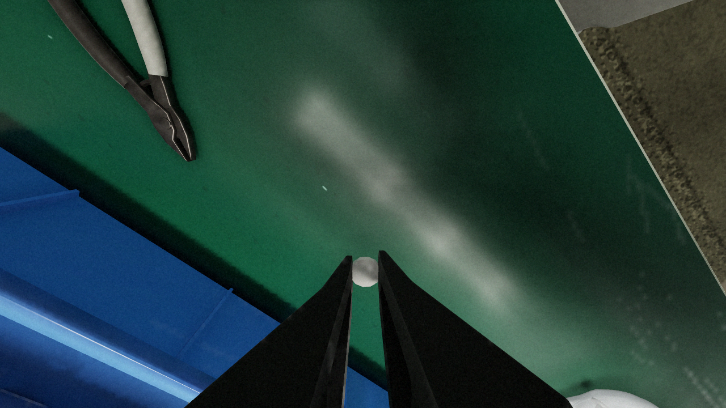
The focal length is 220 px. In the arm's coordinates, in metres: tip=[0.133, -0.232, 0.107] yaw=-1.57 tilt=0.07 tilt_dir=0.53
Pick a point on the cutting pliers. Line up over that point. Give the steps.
Cutting pliers: pixel (141, 22)
Spot straight below the gripper: (367, 209)
Offset right in the picture ≈ -0.120 m
Offset up in the picture ≈ 0.113 m
Picture right, in the arm's axes = (cos(yaw), sin(yaw)) = (cos(-1.57), sin(-1.57)) = (0.001, -1.000)
Picture up, in the arm's axes = (-sin(yaw), cos(yaw)) = (1.000, 0.001)
Move = offset right × picture right + offset up × picture up = -0.120 × (0.001, -1.000) + 0.113 × (1.000, 0.001) = (0.113, 0.120) m
New position = tip + move = (0.133, -0.232) + (0.113, 0.120) = (0.246, -0.112) m
Distance to move = √(0.113² + 0.120²) = 0.165 m
Lined up before the move (within 0.02 m)? 0.165 ≥ 0.02, so no
